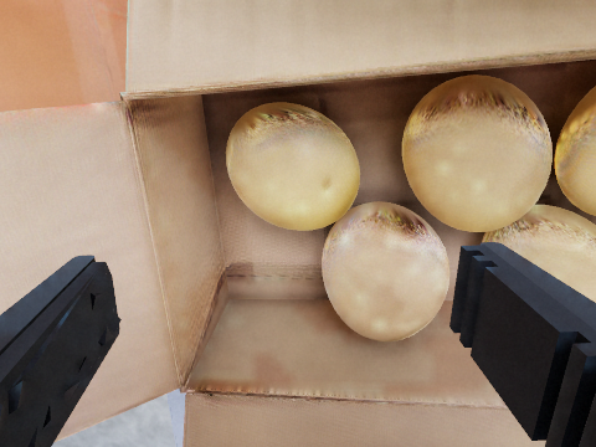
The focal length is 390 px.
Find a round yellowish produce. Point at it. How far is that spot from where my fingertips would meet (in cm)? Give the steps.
Where the fingertips would meet: at (287, 291), depth ≈ 6.9 cm
Round yellowish produce: at (394, 298), depth ≈ 14.8 cm
Forward = object depth − fingertip depth = 14.8 − 6.9 = 7.9 cm
Right of the fingertips ≈ 4.3 cm
Down from the fingertips ≈ 1.6 cm
Distance = √(forward² + right² + down²) = √(7.9² + 4.3² + 1.6²) = 9.1 cm
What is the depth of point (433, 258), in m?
0.152
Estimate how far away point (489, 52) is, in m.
0.097
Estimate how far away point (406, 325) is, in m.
0.152
